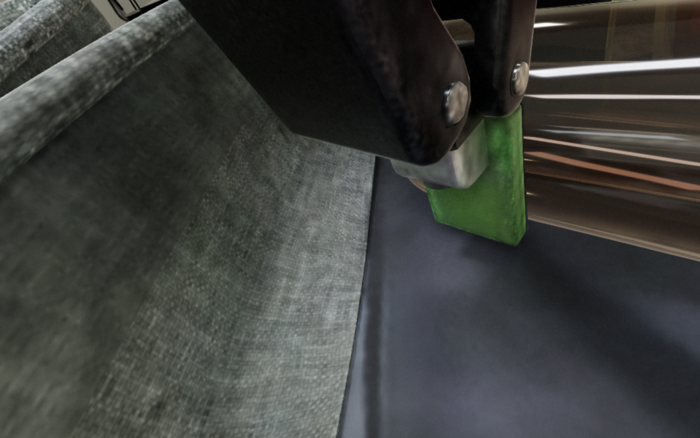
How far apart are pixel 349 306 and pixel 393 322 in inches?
0.54

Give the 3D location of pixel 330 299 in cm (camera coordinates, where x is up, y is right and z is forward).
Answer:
(-2.4, -0.5, 11.1)

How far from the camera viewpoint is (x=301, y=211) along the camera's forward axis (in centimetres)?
14.4

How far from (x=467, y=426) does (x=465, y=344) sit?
1.8cm

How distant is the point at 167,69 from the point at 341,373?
0.092 meters

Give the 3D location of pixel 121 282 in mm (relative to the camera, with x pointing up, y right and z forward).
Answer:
(-13, -46, 77)

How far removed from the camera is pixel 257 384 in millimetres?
99

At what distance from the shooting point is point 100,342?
71 millimetres

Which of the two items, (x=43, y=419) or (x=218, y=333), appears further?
(x=218, y=333)

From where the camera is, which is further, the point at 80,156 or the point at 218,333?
the point at 218,333

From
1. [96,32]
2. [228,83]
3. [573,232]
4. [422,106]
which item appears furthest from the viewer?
[96,32]

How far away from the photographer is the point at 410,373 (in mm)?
90

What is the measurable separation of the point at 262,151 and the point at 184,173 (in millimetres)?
44

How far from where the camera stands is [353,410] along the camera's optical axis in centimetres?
8.9

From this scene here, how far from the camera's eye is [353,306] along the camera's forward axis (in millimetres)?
107

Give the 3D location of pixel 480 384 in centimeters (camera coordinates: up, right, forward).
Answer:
(-3.7, 2.9, 8.3)

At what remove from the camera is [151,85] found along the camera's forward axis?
95 millimetres

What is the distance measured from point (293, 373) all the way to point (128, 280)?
0.045 m

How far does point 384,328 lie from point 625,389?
5.4cm

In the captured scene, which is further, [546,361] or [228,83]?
[228,83]

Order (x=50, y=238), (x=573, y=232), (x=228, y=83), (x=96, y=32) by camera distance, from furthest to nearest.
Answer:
(x=96, y=32) > (x=228, y=83) > (x=573, y=232) > (x=50, y=238)

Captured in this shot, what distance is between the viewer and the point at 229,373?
3.97 inches

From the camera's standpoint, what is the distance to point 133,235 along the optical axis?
0.082m
